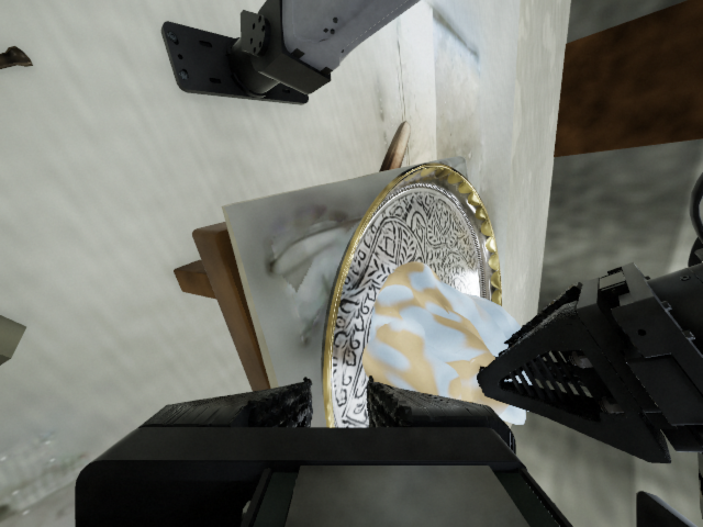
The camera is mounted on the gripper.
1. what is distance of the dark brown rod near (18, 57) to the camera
9.2 inches
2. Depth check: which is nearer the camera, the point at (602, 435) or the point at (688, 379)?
the point at (688, 379)
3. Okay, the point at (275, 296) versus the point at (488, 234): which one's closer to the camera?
the point at (275, 296)
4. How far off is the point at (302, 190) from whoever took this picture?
6.5 inches
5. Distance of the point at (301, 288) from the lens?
6.2 inches
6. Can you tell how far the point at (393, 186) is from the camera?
7.1 inches
